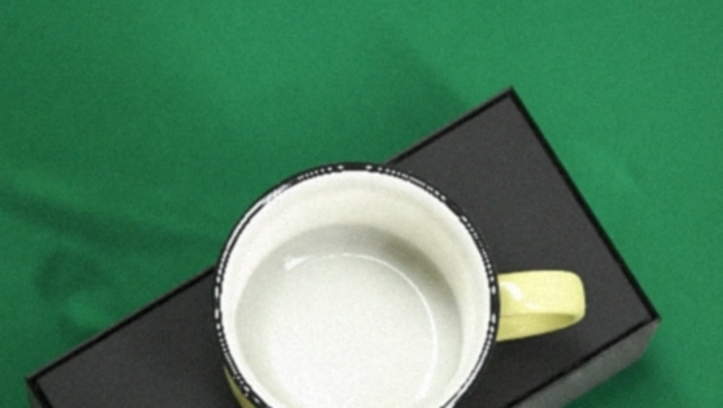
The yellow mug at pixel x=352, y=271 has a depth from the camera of 1.56 m.
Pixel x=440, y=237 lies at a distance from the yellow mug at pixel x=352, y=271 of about 0.06 m.
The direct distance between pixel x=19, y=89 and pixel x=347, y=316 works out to 0.18 m.
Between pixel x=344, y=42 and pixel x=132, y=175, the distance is 0.09 m.
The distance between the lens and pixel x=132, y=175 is 1.65 m.
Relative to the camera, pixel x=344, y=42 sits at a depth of 1.67 m.
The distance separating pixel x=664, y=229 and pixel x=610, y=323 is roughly 0.10 m.
